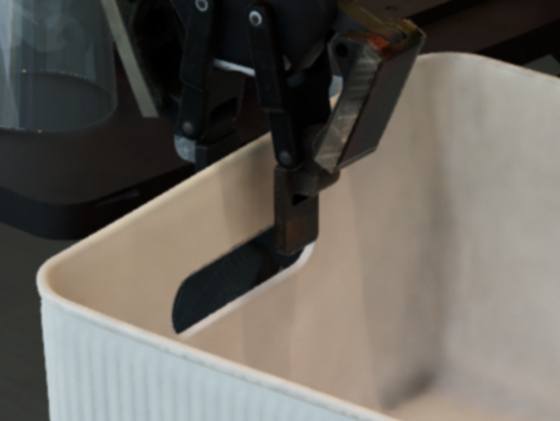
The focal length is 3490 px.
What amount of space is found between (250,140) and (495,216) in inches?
5.08

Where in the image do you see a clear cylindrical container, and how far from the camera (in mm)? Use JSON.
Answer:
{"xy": [13, 44], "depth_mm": 1525}

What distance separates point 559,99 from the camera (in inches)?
56.64

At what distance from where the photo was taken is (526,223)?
4.807 feet

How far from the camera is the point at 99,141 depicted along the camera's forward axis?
60.35 inches

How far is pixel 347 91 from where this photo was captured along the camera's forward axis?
1317 mm

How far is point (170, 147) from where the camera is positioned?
1.53 meters

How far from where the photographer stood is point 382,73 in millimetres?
1309

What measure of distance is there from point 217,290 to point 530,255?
20.6cm

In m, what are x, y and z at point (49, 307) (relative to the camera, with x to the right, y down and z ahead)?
(-0.082, 0.034, 1.246)

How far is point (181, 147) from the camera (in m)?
1.39

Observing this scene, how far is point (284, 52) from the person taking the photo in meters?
1.33

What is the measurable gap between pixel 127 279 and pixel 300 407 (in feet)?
0.47

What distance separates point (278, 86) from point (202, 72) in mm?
36

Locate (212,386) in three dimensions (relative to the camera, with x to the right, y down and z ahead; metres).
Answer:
(-0.023, 0.061, 1.210)
